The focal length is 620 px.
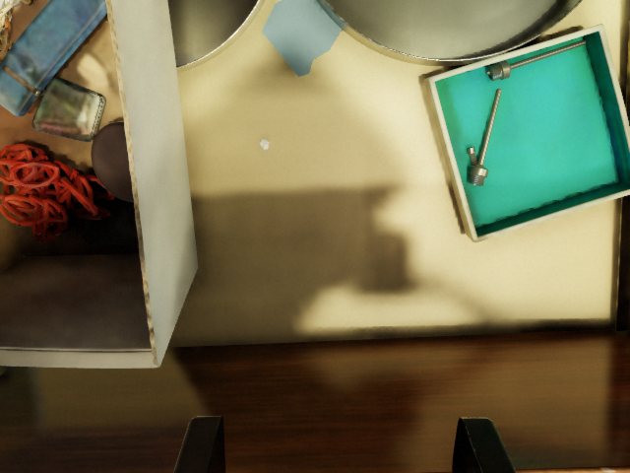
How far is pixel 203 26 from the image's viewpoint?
10.34 inches

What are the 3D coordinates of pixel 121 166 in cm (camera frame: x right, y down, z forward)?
(-7.7, -2.8, 24.5)

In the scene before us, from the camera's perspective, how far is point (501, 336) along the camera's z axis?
0.284m

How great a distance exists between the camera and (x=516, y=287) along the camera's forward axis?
0.930 feet

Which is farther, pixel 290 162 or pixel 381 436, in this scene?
pixel 290 162

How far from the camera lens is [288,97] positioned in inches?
10.60

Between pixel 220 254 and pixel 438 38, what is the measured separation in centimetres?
13.4

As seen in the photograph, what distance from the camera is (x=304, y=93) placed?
26.9 centimetres

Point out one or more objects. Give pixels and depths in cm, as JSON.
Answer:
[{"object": "light blue paper", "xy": [298, 35], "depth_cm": 26.3}, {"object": "thin metal rod", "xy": [502, 71], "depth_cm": 25.6}]

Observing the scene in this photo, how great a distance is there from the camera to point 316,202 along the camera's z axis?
27.7cm

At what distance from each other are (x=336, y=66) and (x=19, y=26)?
0.131 metres

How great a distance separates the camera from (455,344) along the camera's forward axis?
0.277m

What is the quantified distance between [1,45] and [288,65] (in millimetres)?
117

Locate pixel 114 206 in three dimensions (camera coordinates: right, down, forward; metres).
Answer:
(-0.085, -0.013, 0.264)

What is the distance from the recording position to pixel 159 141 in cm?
22.0

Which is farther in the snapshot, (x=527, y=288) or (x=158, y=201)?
(x=527, y=288)

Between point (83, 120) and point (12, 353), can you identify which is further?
point (83, 120)

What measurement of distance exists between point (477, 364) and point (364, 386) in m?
0.051
